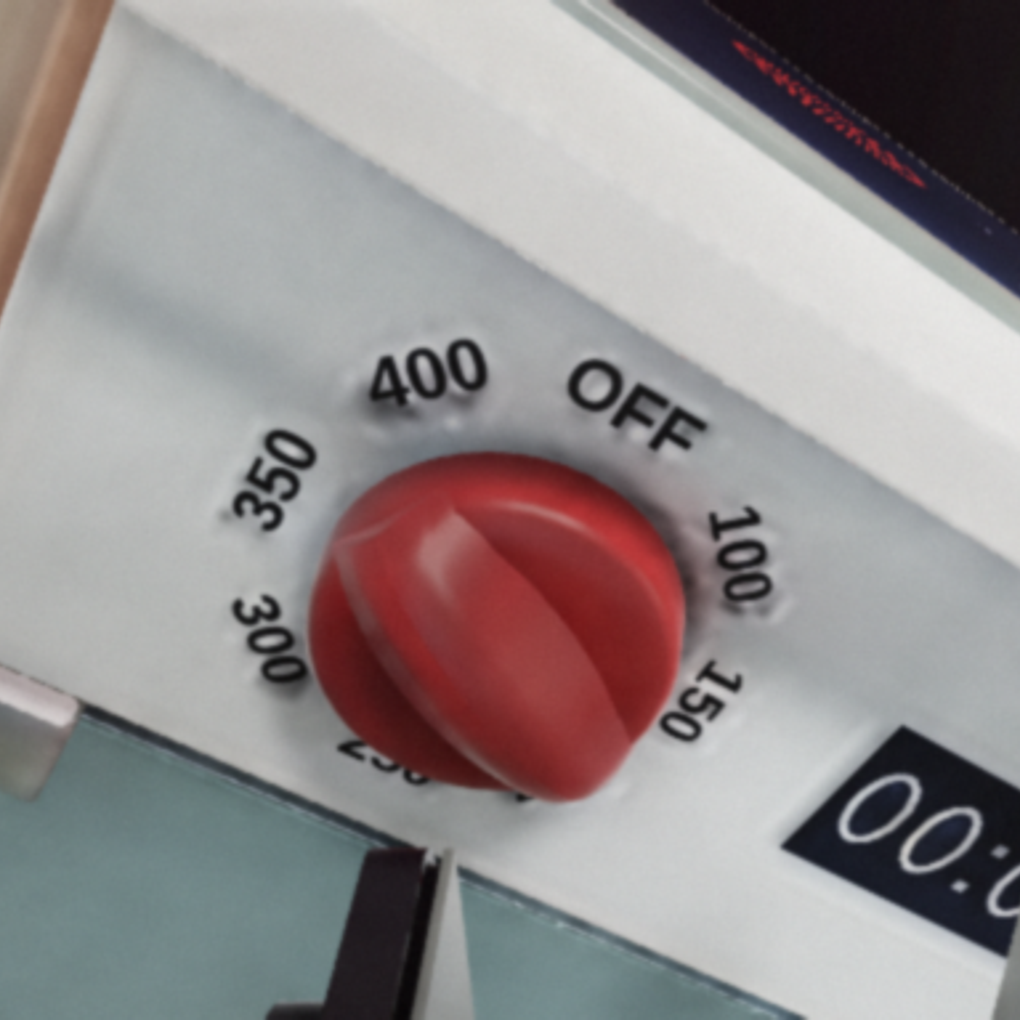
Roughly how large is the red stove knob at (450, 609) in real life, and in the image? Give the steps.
Actual span ≈ 3.7 cm
Endpoints: (313, 575), (679, 667)
Span in pixels = √((679 - 313)² + (667 - 575)²) = 377 px
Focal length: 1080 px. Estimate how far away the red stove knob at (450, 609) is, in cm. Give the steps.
Depth = focal length × actual span / span in pixels = 1080 × 3.7 / 377 = 10.6 cm
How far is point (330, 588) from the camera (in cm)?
10.5
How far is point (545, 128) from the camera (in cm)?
7.5
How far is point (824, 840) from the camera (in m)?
0.13
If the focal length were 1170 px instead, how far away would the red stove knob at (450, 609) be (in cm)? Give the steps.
Depth = focal length × actual span / span in pixels = 1170 × 3.7 / 377 = 11.5 cm
